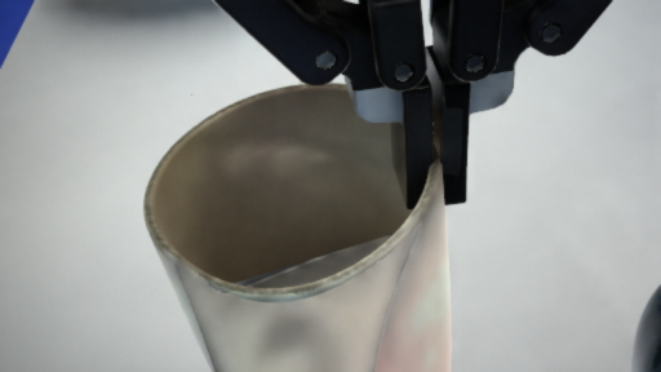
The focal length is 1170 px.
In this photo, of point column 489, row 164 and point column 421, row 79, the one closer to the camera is point column 421, row 79.
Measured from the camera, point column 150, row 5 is 67.8 centimeters away.
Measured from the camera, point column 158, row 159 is 55.0 centimeters away.
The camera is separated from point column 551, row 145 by 51.5 centimeters.
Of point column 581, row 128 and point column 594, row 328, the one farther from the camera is point column 581, row 128.
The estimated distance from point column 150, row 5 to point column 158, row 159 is 15.9 centimeters.
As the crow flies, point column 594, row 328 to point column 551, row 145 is 11.5 centimeters.
